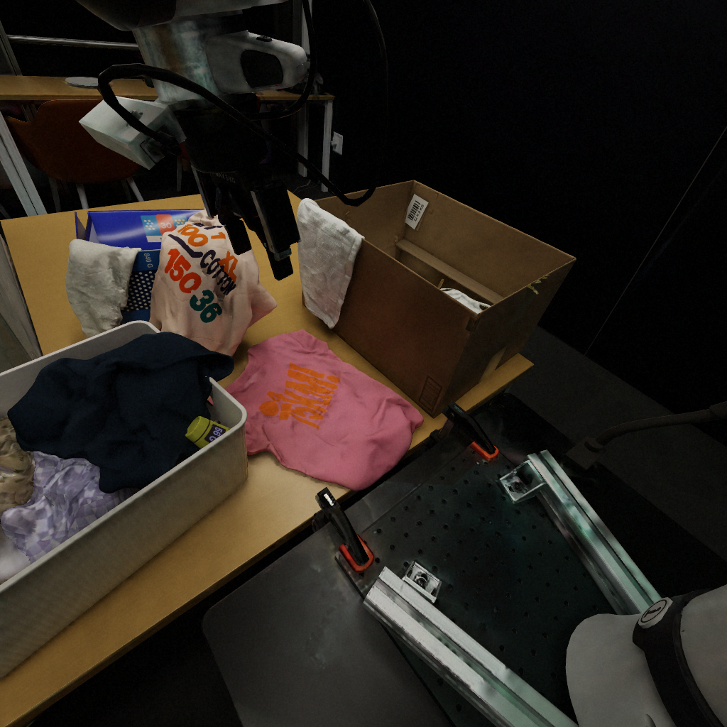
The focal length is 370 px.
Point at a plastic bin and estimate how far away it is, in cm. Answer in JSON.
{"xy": [128, 541], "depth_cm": 45.2}
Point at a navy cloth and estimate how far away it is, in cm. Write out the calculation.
Position in the image: (145, 427)
Endpoints: (40, 371), (187, 432)
Size in the image = sqrt((187 - 40)^2 + (432 - 371)^2) = 159 px
Actual size: about 20.2 cm
Distance = focal length * actual size / size in the image = 370 * 20.2 / 159 = 47.0 cm
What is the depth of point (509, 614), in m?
0.438
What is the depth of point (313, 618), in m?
0.422
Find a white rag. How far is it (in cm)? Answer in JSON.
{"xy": [89, 268], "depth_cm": 61.6}
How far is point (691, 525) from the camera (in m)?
1.500
